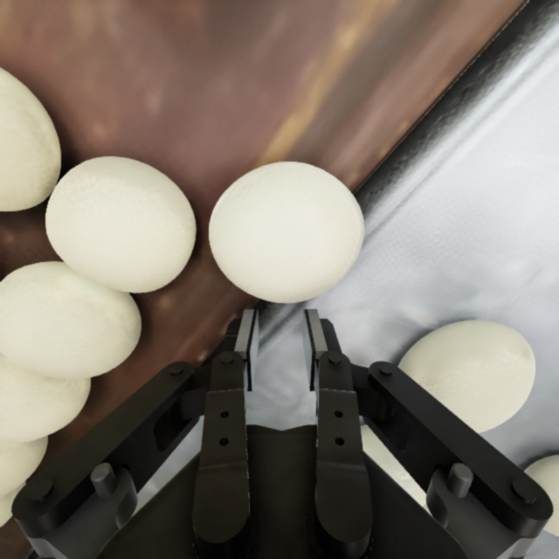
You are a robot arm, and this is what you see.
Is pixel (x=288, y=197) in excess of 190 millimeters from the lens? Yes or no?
No
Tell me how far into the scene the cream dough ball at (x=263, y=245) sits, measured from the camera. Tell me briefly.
It's about 117 millimeters away.
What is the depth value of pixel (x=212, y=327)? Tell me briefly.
Somewhere near 178 millimeters.
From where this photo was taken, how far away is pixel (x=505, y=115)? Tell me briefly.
It's about 128 millimeters away.
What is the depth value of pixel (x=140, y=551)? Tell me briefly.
Close to 66 millimeters.
